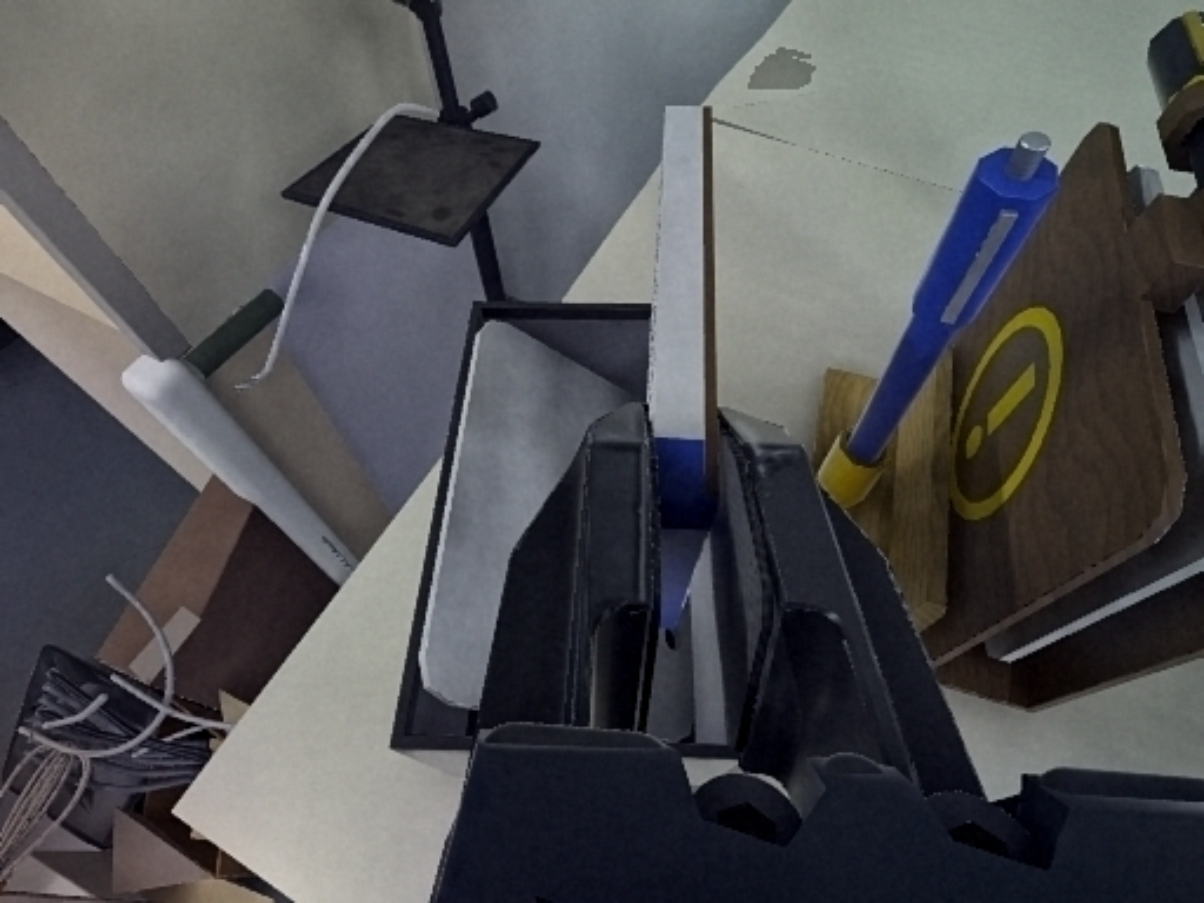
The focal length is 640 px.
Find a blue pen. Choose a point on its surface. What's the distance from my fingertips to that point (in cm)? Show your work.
Where the fingertips would meet: at (678, 418), depth ≈ 10.8 cm
Blue pen: at (981, 233), depth ≈ 12.3 cm
Forward = object depth - fingertip depth = 12.3 - 10.8 = 1.5 cm
Right of the fingertips ≈ 6.0 cm
Down from the fingertips ≈ -3.6 cm
Total distance = √(forward² + right² + down²) = √(1.5² + 6.0² + (-3.6)²) = 7.2 cm
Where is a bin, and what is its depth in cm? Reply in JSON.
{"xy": [626, 360], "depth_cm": 22.5}
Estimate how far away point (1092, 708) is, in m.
0.203
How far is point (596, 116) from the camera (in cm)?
87.7
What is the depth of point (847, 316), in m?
0.292
